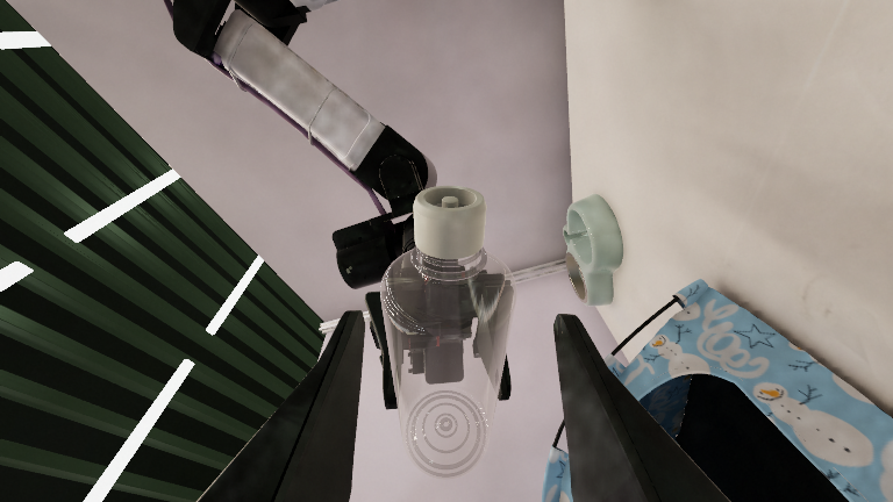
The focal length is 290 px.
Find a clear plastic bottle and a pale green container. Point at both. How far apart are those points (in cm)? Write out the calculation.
Clear plastic bottle: pixel (447, 410), depth ≈ 12.5 cm
Pale green container: pixel (591, 229), depth ≈ 53.7 cm
Difference in the image plane ≈ 29.3 cm
Depth difference = 53.7 − 12.5 = 41.2 cm
Straight-line distance = √(difference in the image plane² + depth difference²) = √(29.3² + 41.2²) = 50.6 cm
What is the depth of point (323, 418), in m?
0.092
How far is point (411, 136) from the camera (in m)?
0.680
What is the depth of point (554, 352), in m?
0.762
